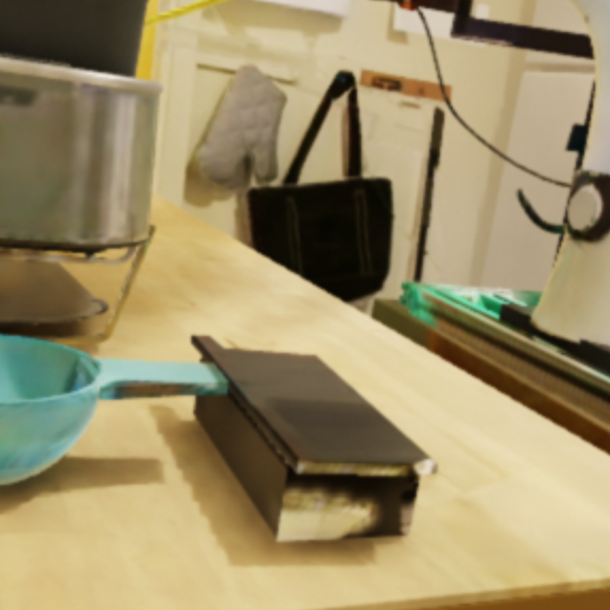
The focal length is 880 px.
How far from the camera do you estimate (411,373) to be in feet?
1.473

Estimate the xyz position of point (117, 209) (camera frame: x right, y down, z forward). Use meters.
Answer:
(-0.077, -0.039, 0.367)

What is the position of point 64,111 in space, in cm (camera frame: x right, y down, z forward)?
(-9.2, -7.4, 34.5)

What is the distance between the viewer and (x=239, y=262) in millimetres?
693

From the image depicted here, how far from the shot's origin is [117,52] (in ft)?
1.197

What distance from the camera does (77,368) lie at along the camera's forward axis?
0.286 meters

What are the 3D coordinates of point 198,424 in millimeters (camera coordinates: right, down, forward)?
(-40, 46, 335)

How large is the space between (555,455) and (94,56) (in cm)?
24.6

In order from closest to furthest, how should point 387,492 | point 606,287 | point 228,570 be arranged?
point 228,570
point 387,492
point 606,287

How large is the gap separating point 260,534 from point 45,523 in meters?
0.060

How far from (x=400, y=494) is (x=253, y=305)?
30.5 cm

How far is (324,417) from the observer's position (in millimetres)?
273

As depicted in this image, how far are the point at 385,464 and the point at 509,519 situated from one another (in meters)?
0.070

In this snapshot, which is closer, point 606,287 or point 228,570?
point 228,570

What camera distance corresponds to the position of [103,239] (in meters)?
0.365

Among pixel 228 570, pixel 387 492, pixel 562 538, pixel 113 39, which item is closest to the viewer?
pixel 228 570

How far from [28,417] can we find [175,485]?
59 millimetres

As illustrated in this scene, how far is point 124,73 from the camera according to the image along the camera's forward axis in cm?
37.1

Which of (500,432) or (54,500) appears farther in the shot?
(500,432)

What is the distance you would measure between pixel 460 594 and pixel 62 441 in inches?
4.69

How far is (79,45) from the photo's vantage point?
14.05 inches

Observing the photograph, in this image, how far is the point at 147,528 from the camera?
0.248 meters
